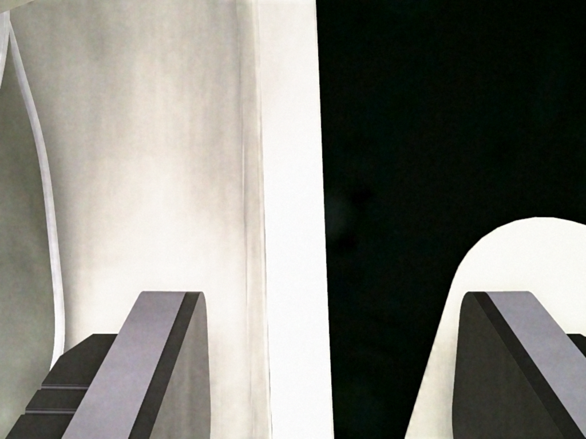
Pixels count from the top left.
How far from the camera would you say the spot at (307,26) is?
~7.9 centimeters.
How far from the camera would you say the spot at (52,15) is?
~12.7 centimeters.
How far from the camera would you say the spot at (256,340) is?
~11.1 centimeters.
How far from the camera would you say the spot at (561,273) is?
~10.6 centimeters.
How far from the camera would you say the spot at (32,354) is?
~10.9 centimeters.
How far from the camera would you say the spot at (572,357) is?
~6.5 centimeters.
